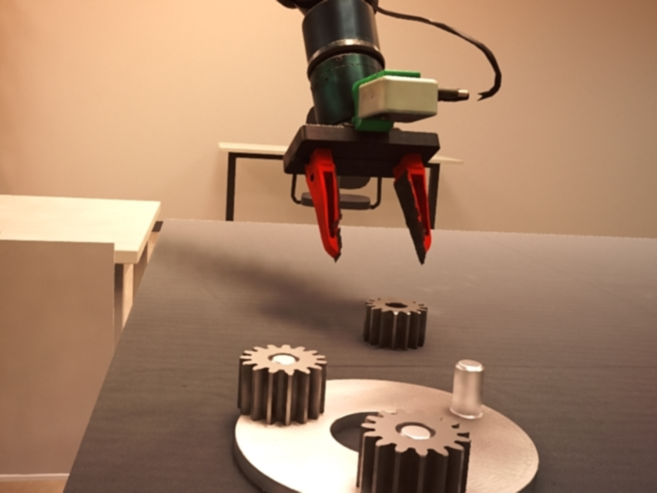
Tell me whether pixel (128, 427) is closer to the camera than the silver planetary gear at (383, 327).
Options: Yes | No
Yes
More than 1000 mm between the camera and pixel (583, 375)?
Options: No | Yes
No
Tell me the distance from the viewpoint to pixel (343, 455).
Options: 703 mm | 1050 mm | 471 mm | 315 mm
315 mm
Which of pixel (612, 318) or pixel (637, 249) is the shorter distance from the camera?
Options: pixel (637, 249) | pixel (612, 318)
pixel (612, 318)
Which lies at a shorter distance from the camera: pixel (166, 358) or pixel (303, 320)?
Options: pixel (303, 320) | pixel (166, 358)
pixel (166, 358)
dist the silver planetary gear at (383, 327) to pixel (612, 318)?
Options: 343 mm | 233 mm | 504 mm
233 mm
